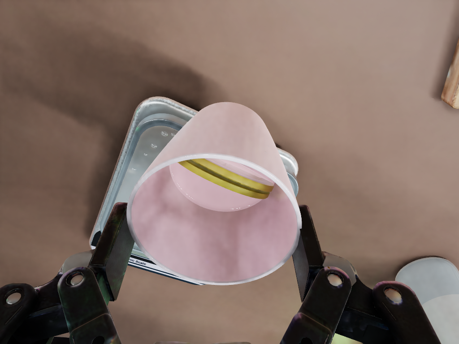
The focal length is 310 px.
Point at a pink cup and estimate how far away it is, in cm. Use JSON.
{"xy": [232, 235], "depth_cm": 17.6}
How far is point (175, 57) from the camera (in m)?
0.23
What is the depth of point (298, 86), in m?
0.24
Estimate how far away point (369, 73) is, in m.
0.24
